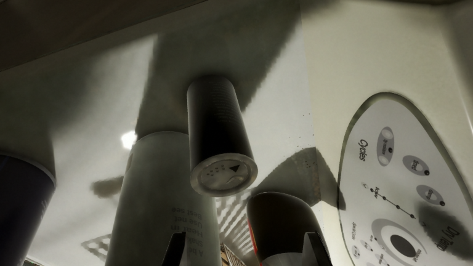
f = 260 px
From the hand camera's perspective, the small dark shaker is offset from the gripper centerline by 1.4 inches up.
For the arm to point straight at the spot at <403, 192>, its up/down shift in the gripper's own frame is 1.0 inches down.
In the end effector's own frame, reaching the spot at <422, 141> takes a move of 4.5 inches to the right, 1.2 inches up and 2.1 inches forward.
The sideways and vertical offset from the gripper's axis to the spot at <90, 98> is 4.8 inches to the left and 1.7 inches up.
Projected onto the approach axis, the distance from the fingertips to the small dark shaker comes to 1.8 inches.
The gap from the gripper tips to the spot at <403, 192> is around 6.1 inches.
